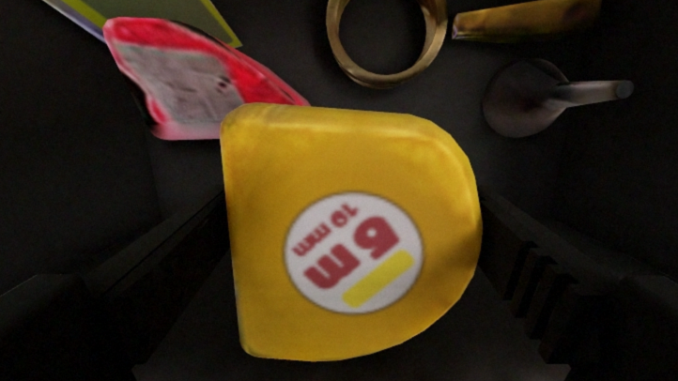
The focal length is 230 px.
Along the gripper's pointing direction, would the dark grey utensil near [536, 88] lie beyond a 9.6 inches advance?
no
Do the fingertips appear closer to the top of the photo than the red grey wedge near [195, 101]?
no
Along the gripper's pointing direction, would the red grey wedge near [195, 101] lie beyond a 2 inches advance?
yes
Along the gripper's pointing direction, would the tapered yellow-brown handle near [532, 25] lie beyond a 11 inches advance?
no
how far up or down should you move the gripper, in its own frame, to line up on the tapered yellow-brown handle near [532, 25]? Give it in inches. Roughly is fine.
up 3 inches
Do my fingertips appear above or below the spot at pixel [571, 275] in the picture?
above
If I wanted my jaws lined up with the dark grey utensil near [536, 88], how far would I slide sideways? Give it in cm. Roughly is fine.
right 13 centimetres
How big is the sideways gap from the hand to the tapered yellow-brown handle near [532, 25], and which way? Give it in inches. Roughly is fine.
right 5 inches
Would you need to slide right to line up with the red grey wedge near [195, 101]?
no
